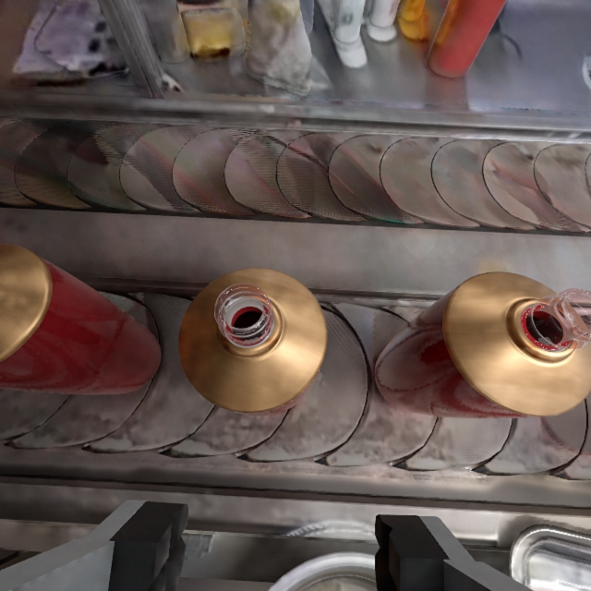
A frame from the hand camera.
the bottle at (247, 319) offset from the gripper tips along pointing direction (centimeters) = 12.5
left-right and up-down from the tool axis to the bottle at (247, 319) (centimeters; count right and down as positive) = -3.1, -6.4
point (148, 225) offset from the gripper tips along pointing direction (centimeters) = 26.8
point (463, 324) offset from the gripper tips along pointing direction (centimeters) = 7.0
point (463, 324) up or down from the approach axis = up
